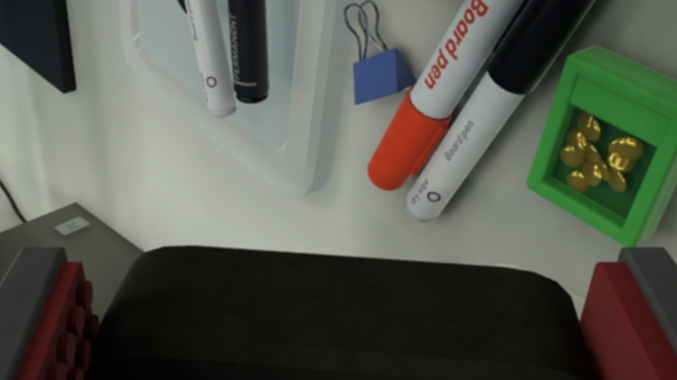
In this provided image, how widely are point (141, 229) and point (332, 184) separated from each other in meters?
0.253

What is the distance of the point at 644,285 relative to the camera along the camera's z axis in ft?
0.267

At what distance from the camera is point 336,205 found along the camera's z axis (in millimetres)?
397

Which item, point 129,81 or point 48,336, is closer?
point 48,336

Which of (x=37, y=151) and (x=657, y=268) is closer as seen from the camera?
(x=657, y=268)

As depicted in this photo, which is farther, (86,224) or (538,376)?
(86,224)

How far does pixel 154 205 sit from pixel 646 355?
1.688 ft

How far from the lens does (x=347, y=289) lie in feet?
0.295

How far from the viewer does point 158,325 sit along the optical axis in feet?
0.275

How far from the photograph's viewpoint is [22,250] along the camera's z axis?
0.270 ft

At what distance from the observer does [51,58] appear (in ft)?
1.925

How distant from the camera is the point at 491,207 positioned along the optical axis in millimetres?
320

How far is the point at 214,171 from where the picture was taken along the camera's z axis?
1.569 feet

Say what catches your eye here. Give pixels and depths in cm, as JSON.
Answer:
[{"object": "blue binder clip", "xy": [380, 68], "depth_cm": 32.5}, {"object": "green square box", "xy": [627, 183], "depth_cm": 24.9}, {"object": "red white marker", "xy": [446, 73], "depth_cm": 28.6}]

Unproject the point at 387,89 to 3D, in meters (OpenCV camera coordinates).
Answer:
(0.020, -0.042, 0.321)

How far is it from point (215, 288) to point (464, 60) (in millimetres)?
208

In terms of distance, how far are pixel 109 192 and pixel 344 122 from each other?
31.5 centimetres

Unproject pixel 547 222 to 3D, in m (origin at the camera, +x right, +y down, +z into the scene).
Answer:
(0.081, 0.013, 0.301)
